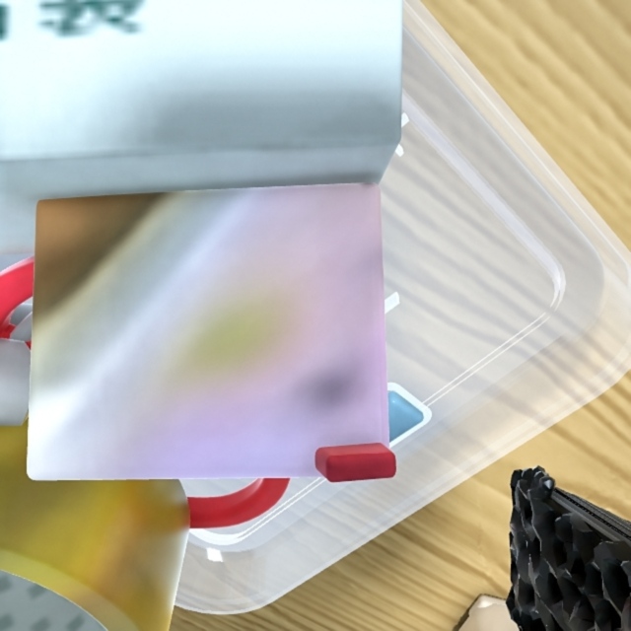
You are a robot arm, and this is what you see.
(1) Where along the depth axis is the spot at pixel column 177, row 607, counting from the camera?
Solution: 27 cm
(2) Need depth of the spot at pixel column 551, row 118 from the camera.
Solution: 15 cm
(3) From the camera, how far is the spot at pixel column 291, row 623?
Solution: 27 cm
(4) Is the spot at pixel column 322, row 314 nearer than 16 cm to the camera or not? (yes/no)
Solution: yes
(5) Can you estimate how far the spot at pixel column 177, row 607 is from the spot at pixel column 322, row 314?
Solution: 24 cm
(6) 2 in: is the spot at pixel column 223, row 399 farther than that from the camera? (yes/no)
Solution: yes
